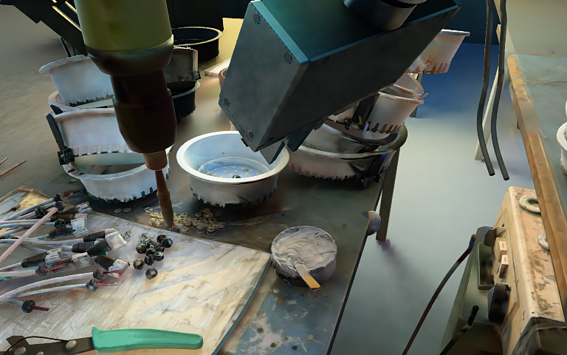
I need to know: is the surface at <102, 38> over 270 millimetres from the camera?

No.

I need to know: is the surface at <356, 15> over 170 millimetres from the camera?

Yes.

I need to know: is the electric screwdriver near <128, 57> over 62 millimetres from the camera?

Yes.

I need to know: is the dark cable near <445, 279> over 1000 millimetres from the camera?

No.

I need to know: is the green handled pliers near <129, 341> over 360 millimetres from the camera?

No.

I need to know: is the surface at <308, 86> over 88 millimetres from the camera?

Yes.

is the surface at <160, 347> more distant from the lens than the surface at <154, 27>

Yes.

